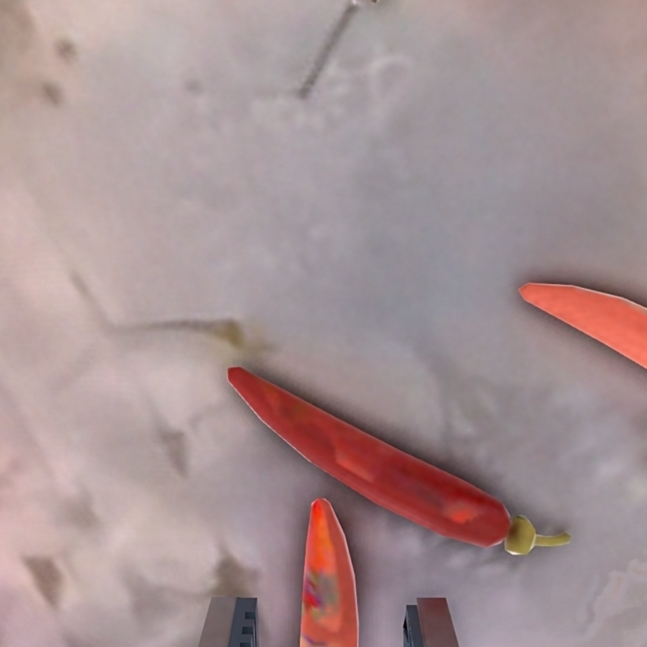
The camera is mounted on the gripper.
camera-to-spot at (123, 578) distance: 164 mm
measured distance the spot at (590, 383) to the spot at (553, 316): 17 mm
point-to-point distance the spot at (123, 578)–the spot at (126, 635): 15 mm
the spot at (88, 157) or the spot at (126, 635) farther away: The spot at (126, 635)
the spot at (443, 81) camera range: 137 mm
